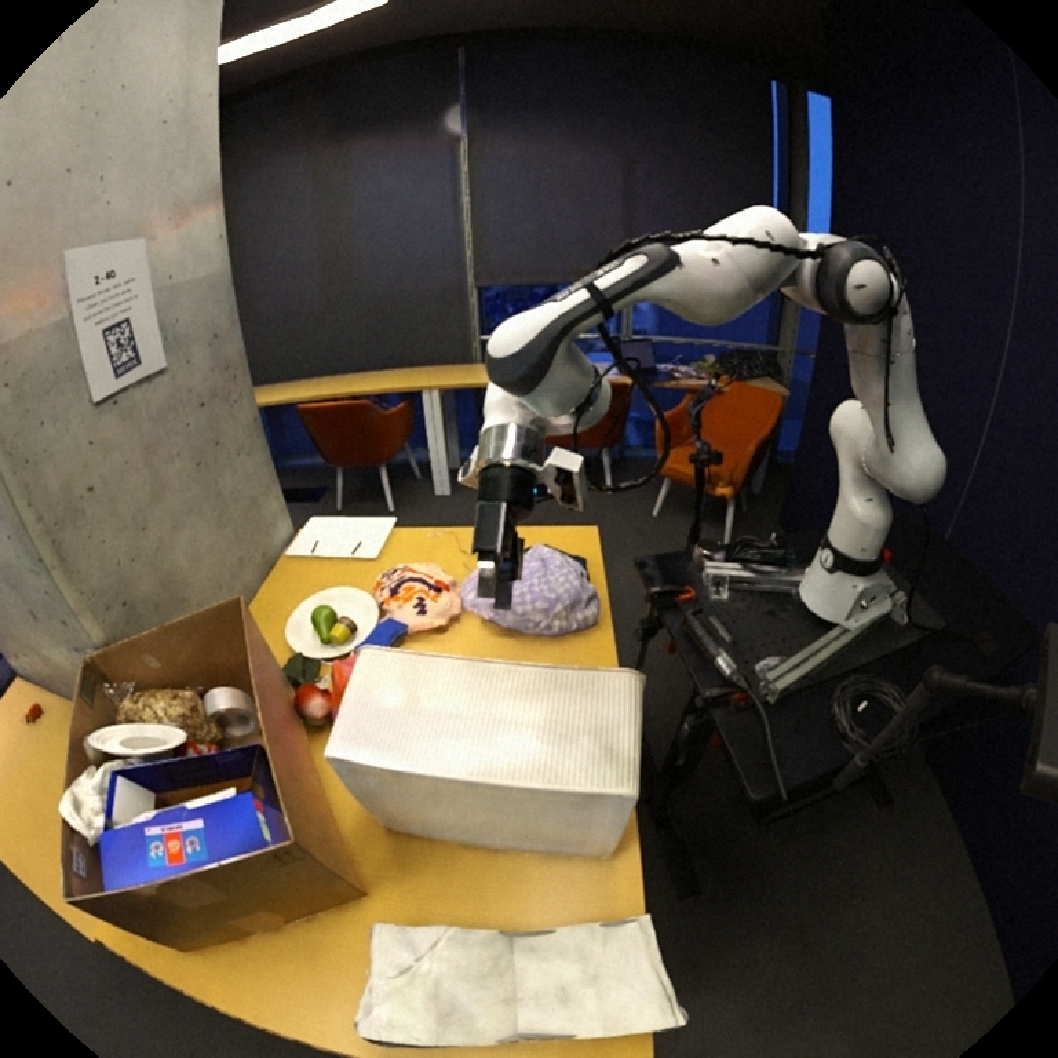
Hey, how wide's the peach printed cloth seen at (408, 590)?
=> around 0.183 m
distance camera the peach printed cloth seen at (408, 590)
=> around 1.008 m
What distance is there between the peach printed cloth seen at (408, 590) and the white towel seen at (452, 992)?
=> around 0.791 m
